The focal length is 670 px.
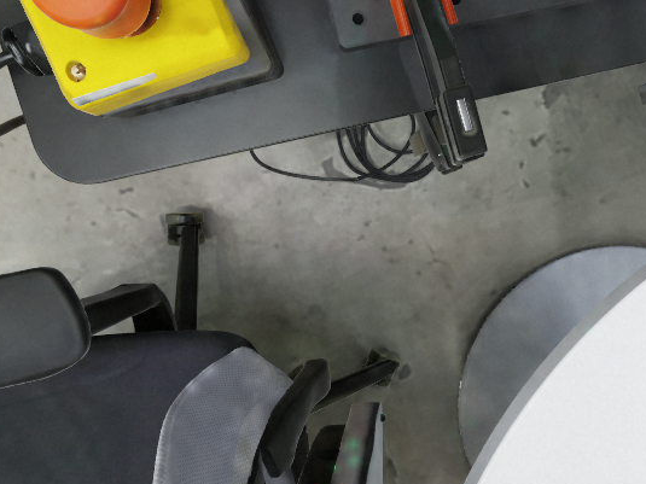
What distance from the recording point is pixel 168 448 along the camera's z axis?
0.530 m

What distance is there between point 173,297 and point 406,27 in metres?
0.951

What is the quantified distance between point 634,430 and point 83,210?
0.973 m

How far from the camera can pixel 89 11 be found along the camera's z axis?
10.25 inches

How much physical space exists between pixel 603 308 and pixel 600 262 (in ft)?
2.427

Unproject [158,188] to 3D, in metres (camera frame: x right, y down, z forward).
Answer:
(-0.268, -0.089, 1.193)

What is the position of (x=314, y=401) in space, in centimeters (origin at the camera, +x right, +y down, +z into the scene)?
(-0.7, 18.8, 80.3)

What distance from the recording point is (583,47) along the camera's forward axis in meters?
0.350

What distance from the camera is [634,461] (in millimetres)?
485

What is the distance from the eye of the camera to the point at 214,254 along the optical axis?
120.2cm

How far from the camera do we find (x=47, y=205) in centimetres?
120.2

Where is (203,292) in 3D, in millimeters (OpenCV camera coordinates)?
(-200, 88, 1211)

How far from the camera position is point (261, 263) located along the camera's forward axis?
1.202 metres

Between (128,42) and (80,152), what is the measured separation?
8.3 cm

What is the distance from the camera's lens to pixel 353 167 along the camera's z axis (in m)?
1.164

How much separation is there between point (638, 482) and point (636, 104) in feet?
2.802

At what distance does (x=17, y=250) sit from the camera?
3.976ft
